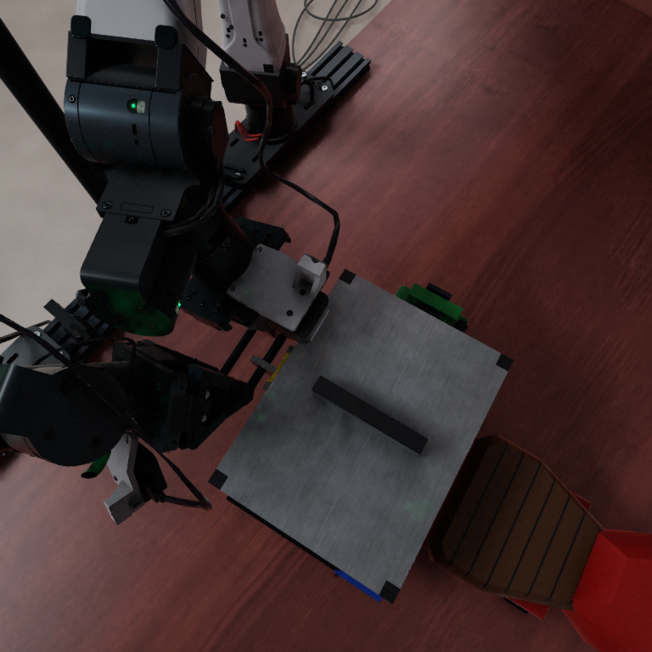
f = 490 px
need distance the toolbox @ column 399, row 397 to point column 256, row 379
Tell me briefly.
Somewhere around 13.7 centimetres.
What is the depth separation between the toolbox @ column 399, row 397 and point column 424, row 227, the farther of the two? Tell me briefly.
Just about 25.0 centimetres.
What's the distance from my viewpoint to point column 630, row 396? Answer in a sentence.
That's 59.4 centimetres.
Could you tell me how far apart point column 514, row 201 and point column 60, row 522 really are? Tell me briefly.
Best guess: 69.4 centimetres.
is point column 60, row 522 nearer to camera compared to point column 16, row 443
no
